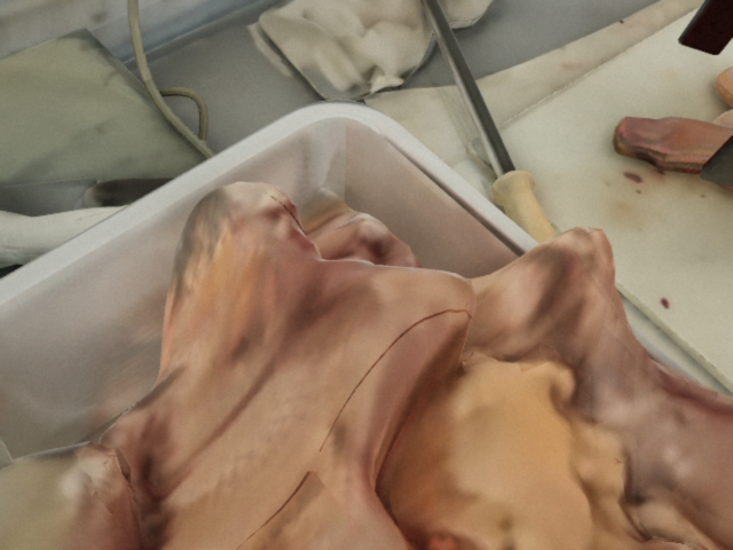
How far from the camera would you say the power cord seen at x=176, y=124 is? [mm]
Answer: 410 mm.
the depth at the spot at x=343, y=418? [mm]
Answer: 159 mm.
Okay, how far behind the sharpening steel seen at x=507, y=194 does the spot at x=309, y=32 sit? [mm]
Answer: 101 mm.
